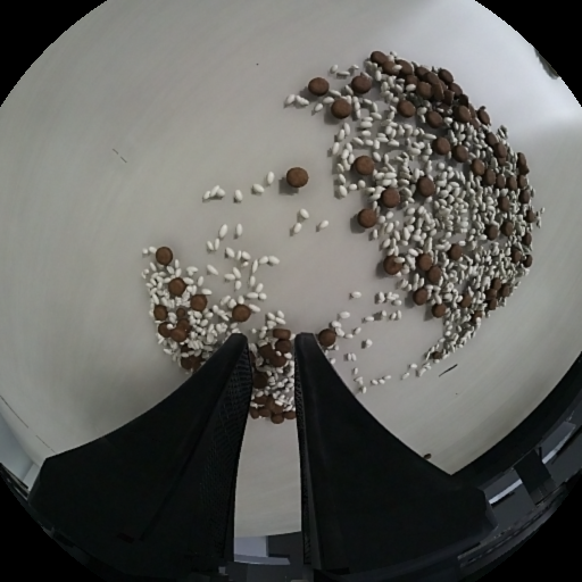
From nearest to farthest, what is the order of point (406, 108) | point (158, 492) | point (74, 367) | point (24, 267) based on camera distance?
point (158, 492) → point (406, 108) → point (24, 267) → point (74, 367)

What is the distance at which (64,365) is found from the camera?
0.117 m

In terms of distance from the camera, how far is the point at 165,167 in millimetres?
75

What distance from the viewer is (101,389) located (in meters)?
0.123

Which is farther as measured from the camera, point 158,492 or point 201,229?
point 201,229

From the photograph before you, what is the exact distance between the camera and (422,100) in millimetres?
61

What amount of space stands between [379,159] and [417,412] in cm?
14.7

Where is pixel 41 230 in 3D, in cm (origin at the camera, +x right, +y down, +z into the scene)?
(-14.6, -3.6, 8.0)

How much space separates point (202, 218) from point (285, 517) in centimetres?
36.6

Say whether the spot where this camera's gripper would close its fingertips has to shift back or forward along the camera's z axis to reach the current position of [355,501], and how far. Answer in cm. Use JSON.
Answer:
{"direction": "back", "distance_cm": 6.1}

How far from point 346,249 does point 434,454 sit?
0.703 ft

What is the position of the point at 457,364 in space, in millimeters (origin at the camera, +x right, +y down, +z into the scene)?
(99, 44, 112)

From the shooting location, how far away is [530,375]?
12.6 centimetres

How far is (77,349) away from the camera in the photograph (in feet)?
0.361

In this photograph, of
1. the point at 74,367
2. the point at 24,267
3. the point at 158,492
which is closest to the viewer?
the point at 158,492

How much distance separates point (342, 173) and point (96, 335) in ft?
0.501

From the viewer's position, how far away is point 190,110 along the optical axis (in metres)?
0.067

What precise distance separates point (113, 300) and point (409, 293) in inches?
5.58

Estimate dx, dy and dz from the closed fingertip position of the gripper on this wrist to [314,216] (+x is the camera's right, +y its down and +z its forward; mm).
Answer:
(15, -50, 2)

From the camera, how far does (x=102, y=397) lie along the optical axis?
0.415ft

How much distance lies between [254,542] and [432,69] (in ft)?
4.743

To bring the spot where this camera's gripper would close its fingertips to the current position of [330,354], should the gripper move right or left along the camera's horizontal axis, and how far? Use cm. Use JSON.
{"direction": "right", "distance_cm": 2.4}

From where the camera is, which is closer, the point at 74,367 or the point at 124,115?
the point at 124,115

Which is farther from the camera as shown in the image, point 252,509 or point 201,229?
point 252,509

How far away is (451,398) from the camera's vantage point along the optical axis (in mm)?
124

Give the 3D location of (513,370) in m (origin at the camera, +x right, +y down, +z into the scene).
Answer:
(0.173, 0.061, 0.119)

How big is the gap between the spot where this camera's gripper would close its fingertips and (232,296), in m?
0.030
